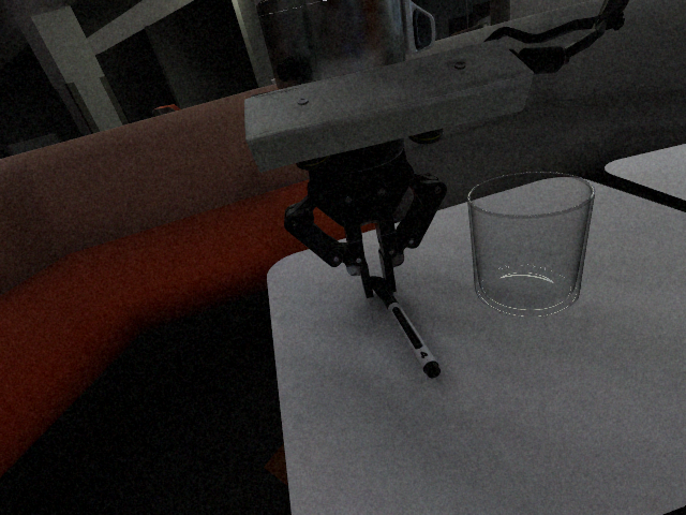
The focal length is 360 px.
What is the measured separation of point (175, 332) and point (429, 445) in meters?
1.519

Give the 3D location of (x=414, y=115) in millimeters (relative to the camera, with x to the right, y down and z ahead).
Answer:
(33, -65, 165)

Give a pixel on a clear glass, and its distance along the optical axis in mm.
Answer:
(511, 266), 253 mm

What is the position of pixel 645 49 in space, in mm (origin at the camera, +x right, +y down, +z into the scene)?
(1099, -752, 1303)

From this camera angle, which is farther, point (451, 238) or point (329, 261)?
point (451, 238)

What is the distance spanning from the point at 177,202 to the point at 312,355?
1.174m

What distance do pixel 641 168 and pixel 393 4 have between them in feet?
1.380

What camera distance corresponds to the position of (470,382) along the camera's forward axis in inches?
9.32

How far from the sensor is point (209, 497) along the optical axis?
86.4cm

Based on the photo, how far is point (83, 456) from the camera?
41.52 inches

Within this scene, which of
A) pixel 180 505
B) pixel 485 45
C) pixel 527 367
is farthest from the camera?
pixel 180 505

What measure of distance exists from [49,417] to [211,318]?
2.875 feet

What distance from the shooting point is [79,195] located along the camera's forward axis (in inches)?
46.90

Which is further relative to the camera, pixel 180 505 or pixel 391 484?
pixel 180 505

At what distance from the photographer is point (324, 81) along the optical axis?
17.9 centimetres

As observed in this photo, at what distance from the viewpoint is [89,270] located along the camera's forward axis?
1053 mm

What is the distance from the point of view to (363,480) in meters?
0.198

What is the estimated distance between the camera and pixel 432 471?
7.63 inches
